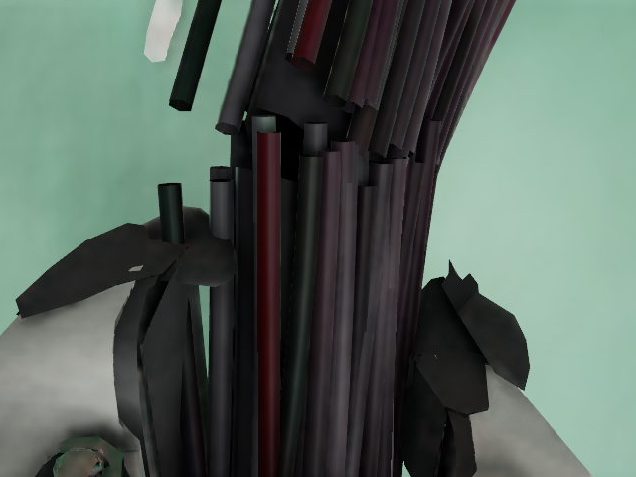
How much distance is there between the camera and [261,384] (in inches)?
3.84

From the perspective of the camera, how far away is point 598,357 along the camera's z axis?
0.219 meters

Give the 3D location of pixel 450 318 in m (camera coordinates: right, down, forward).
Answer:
(0.020, 0.012, 0.120)

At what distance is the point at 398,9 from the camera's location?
0.101 meters

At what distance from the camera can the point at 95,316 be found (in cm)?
8.8

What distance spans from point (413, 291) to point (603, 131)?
0.400 ft

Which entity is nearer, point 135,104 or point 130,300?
point 130,300

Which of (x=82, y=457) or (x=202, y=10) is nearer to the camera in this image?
(x=82, y=457)

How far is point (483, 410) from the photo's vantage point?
0.346ft

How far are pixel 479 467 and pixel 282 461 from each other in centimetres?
2.5

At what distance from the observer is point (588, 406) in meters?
0.220

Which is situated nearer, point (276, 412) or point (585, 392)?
point (276, 412)

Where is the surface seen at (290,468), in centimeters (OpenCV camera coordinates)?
(-0.4, 3.0, 10.1)

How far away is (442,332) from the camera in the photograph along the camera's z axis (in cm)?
11.8

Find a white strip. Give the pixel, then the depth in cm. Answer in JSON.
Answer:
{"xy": [170, 9], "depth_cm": 20.1}

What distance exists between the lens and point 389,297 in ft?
0.338

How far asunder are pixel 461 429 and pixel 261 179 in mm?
42
